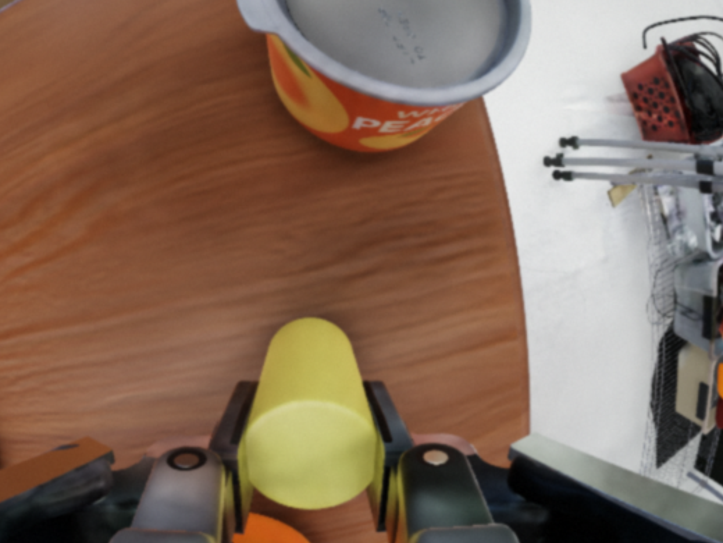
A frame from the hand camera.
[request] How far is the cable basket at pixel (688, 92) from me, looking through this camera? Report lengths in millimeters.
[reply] Along the camera's viewing axis, the cable basket at pixel (688, 92) is 611 mm out.
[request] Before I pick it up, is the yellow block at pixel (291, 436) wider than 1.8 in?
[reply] no
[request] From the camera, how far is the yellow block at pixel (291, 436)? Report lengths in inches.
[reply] In this image, the depth of the yellow block at pixel (291, 436) is roughly 3 in.
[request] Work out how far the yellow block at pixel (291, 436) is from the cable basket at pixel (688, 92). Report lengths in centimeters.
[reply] The yellow block at pixel (291, 436) and the cable basket at pixel (688, 92) sit about 125 cm from each other.
